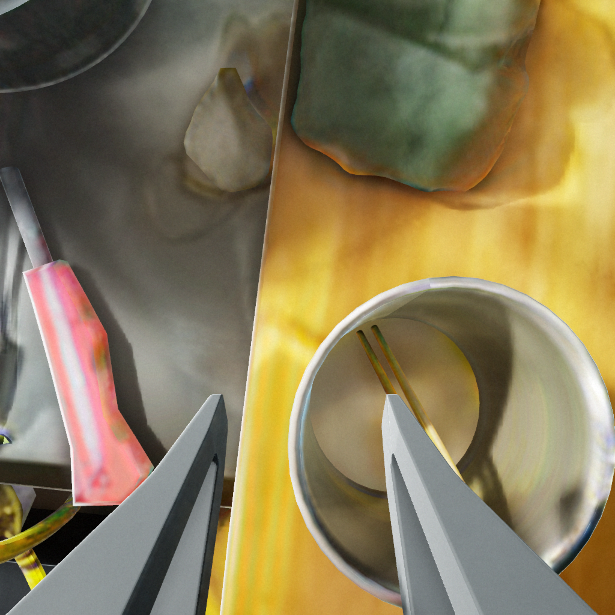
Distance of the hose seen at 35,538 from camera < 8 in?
Nope.
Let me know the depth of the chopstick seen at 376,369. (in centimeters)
23.0 cm.
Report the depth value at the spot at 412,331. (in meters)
0.253 m.
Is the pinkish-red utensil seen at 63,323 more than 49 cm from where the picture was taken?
Nope.
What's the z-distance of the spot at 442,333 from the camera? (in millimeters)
254 mm.
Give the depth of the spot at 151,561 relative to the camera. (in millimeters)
71 mm.
